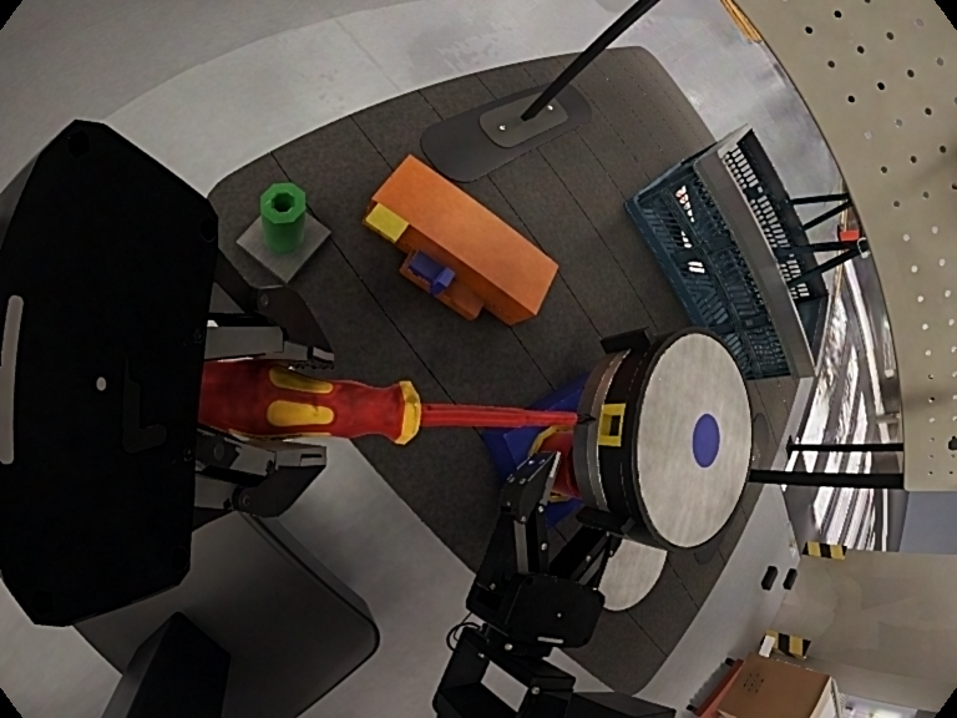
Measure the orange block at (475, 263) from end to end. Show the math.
True size: about 15.5 cm
Edges: (376, 192), (538, 309)
Apparent size = sqrt((538 - 376)^2 + (309 - 192)^2) = 200 px
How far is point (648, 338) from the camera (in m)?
0.228
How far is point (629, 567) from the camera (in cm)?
37.8
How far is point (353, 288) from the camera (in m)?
0.299
